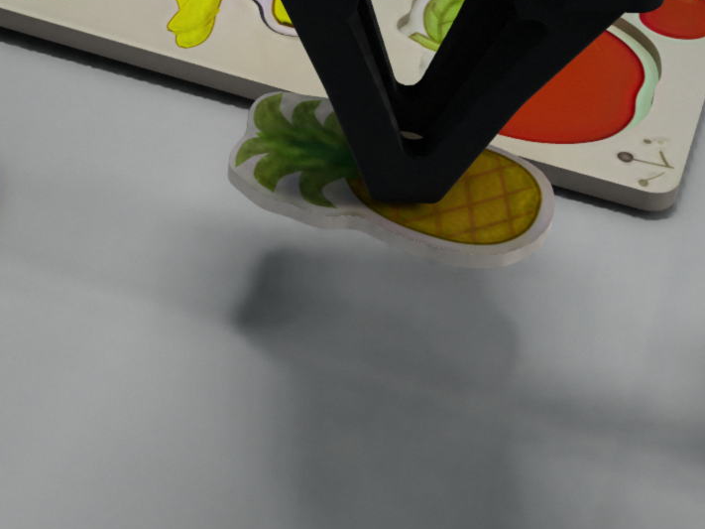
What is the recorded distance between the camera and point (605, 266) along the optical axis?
0.47m

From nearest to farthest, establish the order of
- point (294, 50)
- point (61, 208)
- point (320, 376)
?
point (320, 376)
point (61, 208)
point (294, 50)

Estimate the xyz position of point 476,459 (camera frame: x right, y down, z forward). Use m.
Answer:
(0.025, 0.040, 0.428)

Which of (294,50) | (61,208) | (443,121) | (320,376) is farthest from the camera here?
(294,50)

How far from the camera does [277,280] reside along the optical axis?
0.46m

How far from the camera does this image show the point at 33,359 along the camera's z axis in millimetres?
435

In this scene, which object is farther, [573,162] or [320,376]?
[573,162]

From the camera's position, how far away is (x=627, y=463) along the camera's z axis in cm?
43.1

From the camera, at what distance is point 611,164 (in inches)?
19.32

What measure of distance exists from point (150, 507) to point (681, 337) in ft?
0.42

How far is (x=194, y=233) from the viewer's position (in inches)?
18.48

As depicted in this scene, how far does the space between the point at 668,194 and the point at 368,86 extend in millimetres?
118

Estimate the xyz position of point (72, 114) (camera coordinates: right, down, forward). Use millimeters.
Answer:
(-66, -36, 496)

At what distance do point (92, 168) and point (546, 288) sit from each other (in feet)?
0.35

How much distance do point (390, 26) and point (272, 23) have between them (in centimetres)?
3.0

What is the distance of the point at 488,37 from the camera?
16.36 inches

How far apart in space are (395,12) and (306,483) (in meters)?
0.15

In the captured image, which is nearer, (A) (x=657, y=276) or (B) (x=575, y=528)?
(B) (x=575, y=528)

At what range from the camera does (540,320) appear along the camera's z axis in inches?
18.11

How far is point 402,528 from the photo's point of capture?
0.41 m

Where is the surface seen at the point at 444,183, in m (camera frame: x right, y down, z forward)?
(0.018, -0.016, 0.418)

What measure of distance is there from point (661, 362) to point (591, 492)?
0.142 ft
